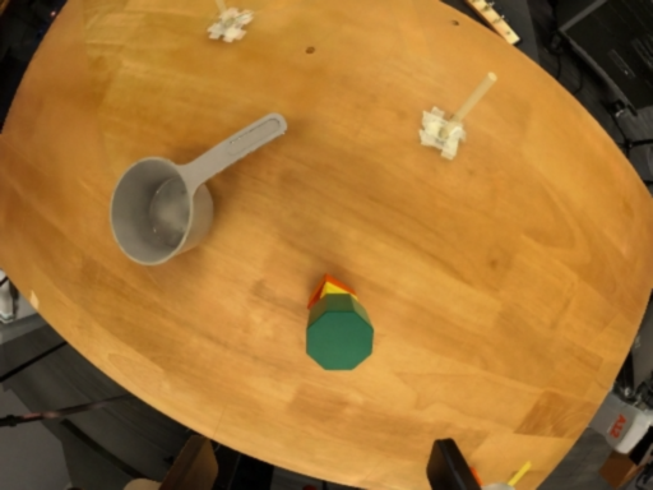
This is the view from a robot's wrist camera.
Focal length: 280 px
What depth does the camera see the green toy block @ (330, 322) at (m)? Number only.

0.150

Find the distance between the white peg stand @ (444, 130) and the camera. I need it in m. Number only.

0.229

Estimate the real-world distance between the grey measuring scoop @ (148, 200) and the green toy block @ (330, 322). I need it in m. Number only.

0.216

